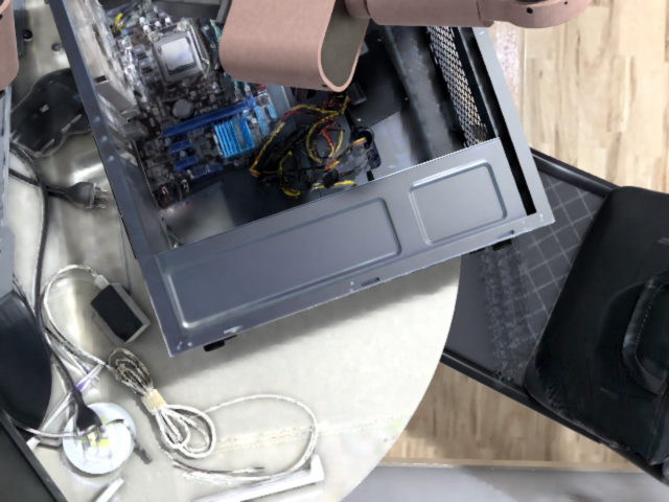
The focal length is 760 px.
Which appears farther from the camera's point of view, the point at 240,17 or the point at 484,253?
the point at 484,253

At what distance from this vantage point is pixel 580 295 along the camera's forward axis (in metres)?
1.185

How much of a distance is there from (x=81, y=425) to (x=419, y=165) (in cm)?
48.2

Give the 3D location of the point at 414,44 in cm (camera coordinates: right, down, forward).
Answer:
(9.5, -24.6, 90.9)

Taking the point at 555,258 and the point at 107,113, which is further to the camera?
the point at 555,258

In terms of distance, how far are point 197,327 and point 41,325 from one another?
0.276 metres

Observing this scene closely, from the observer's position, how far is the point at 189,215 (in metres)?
0.901

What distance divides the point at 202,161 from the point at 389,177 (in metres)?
0.262

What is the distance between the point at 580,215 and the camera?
1260mm

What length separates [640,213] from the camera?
117.8 cm

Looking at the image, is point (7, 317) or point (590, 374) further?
point (590, 374)

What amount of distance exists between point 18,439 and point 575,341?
783mm

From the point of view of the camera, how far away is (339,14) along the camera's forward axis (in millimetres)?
550

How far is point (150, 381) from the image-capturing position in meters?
0.893

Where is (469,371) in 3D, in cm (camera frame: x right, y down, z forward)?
(22.1, 19.7, 124.3)

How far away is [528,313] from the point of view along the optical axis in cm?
125.3

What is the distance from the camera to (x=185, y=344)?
72.7 centimetres
